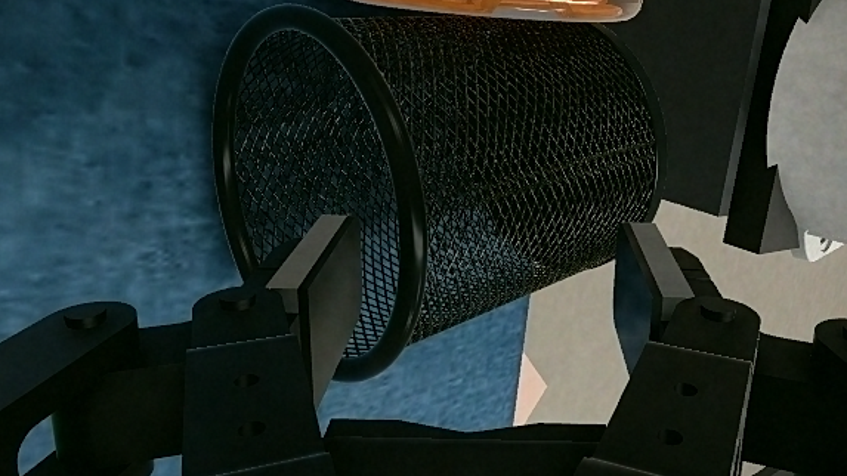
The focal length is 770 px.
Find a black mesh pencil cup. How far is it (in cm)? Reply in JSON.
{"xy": [559, 157], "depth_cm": 24.2}
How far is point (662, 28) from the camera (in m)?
0.435
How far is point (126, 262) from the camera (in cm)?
20.3
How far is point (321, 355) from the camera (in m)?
0.125
